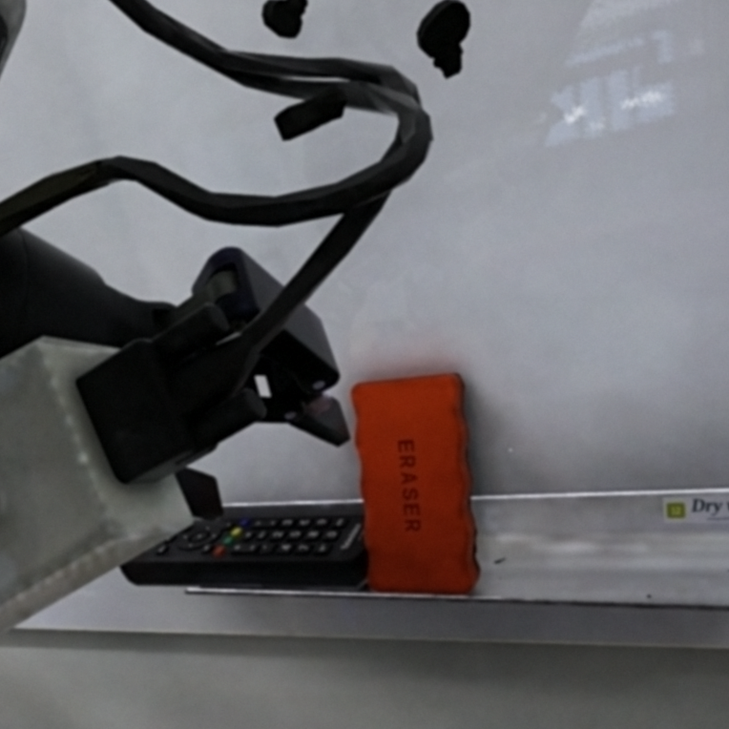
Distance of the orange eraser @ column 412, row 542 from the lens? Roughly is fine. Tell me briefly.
0.35 meters.
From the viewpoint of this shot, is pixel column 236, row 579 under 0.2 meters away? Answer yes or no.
no
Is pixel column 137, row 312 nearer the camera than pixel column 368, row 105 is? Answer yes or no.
no
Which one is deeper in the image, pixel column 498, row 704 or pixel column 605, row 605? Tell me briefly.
Pixel column 498, row 704, by depth.
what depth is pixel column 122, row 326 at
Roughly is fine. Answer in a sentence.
That's 0.21 meters.
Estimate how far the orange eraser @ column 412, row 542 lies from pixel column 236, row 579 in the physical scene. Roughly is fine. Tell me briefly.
Best guess: 0.11 meters.
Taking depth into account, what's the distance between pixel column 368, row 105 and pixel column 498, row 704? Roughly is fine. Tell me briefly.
Somewhere around 0.42 meters.
